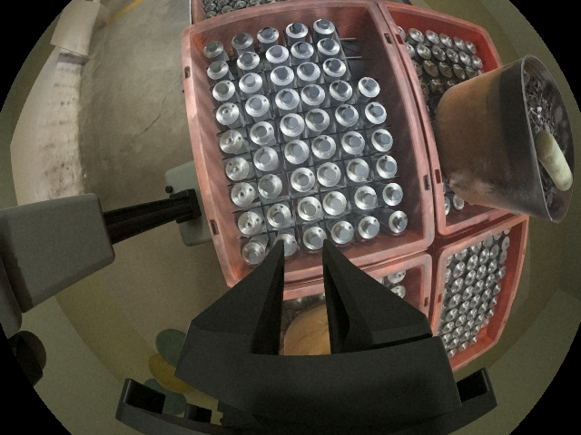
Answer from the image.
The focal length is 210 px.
Input: What is the distance between point [475, 237] and point [485, 319], measured point to point? I need it in meters. Tell me briefly.
Output: roughly 0.336 m
Input: Estimate how far from the lens point [475, 237] is. I need it in meters. Answer in a sentence.
Output: That's 0.253 m.
Input: Taking point [376, 222] as the reference, how far behind it is point [485, 319] in depth? I need it in meters. Tell me briefly.
Output: Approximately 0.060 m.
Input: Find which of point [261, 130] and point [412, 292] lies farther from the camera. Tell me briefly.
Output: Probably point [412, 292].
